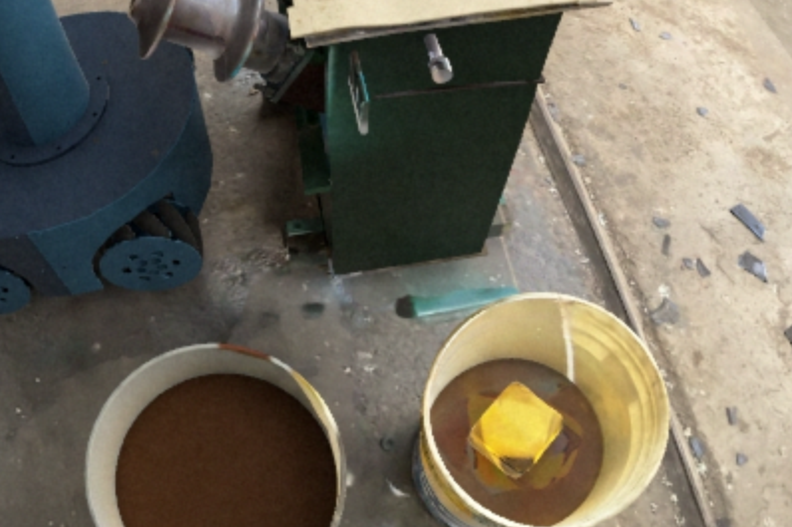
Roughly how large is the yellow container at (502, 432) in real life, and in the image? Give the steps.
Physical size ~ 11.1 cm
Opposite edges: (490, 461), (540, 399)
Size in the image = sqrt((540 - 490)**2 + (461 - 399)**2) = 80 px
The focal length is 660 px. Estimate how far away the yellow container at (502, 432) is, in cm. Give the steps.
Distance = focal length * physical size / size in the image = 660 * 11.1 / 80 = 91.6 cm
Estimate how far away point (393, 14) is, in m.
0.641
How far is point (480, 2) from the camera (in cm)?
65.5
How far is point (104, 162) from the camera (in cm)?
95.2
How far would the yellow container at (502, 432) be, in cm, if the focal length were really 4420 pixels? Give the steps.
Distance = focal length * physical size / size in the image = 4420 * 11.1 / 80 = 613.3 cm
